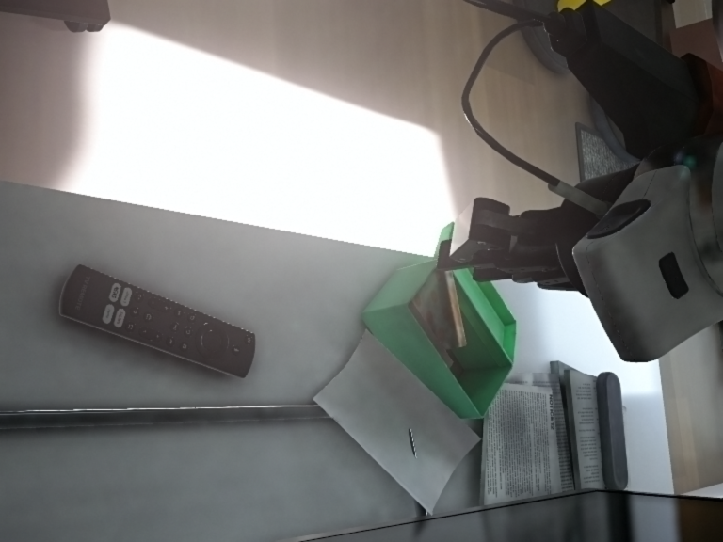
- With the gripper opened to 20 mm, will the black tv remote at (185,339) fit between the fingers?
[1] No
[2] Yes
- [1]
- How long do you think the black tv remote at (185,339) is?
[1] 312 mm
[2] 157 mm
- [2]
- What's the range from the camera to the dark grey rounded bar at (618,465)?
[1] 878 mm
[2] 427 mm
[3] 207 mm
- [1]
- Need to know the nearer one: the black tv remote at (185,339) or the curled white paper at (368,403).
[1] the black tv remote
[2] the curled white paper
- [1]
